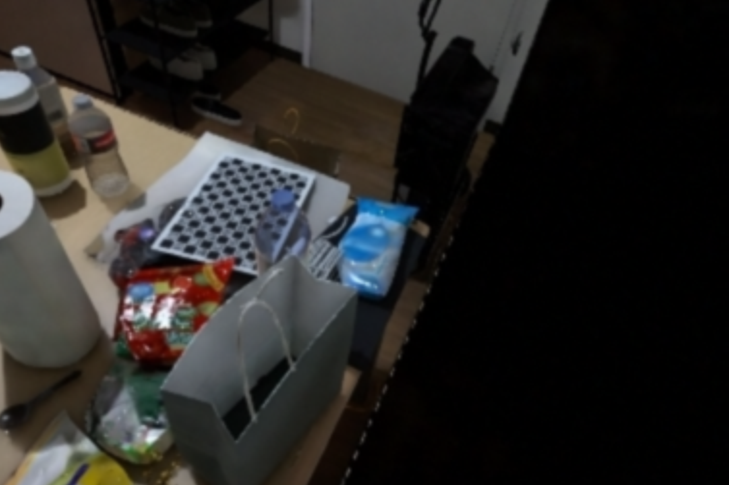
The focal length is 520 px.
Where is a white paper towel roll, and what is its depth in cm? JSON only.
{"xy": [26, 298], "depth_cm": 63.9}
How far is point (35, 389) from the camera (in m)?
0.737
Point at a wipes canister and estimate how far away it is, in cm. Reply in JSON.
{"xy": [28, 153], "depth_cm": 88.6}
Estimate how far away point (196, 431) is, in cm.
59.3
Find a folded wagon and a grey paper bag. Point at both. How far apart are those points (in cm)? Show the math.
Folded wagon: at (422, 182), depth ~ 153.3 cm
Grey paper bag: at (229, 399), depth ~ 72.6 cm
Gap in the image plane ~ 50.1 cm
Depth gap = 153.3 - 72.6 = 80.7 cm
Total distance = sqrt(gap in the image plane**2 + depth gap**2) = sqrt(50.1**2 + 80.7**2) = 95.0 cm
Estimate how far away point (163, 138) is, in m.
1.117
